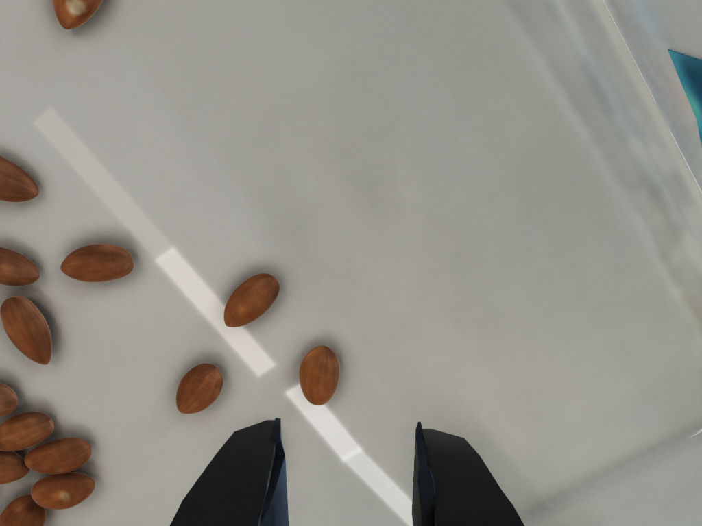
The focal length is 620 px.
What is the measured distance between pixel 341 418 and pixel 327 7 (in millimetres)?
118

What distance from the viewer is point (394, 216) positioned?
167 millimetres

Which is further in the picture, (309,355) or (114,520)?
(114,520)

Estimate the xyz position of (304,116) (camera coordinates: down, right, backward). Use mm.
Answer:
(-37, -12, -157)

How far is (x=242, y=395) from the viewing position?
7.46 inches

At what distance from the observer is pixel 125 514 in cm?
20.8

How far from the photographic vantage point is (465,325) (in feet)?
0.589

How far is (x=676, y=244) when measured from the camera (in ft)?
0.555

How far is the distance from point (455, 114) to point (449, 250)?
0.037 meters

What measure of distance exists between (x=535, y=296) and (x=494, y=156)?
0.043 m

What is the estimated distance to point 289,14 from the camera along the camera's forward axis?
0.487 feet

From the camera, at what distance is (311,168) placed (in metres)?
0.163

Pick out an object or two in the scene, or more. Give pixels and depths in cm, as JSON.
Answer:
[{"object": "brown almond", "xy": [319, 359], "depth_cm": 17.7}]

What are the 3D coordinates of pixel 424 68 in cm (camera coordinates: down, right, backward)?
(-4.8, 1.8, -15.3)

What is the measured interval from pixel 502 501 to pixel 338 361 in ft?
0.247

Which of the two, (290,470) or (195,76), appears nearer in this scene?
(195,76)

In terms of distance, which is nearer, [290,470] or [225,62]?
[225,62]

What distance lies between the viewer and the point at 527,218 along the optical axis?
167 millimetres
